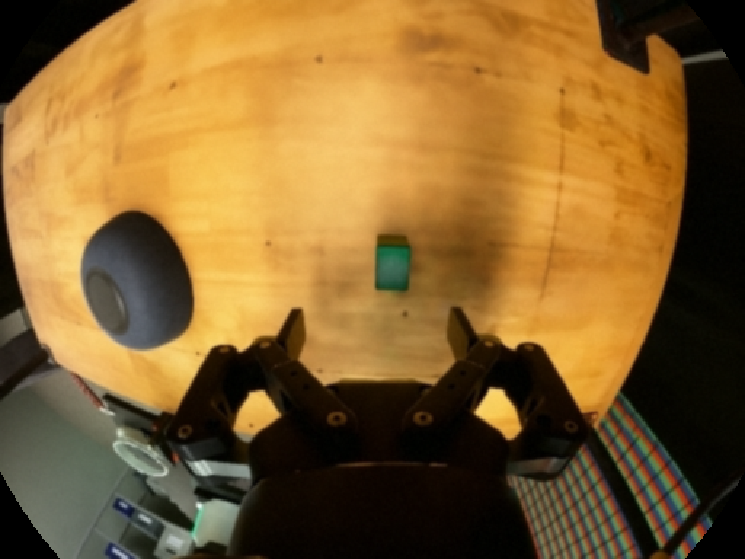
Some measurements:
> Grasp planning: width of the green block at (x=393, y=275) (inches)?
about 1.0 inches
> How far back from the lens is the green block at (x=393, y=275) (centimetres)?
about 21.8 centimetres
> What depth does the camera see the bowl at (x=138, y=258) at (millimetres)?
about 211 millimetres
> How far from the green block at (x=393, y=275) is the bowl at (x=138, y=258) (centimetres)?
about 23.8 centimetres
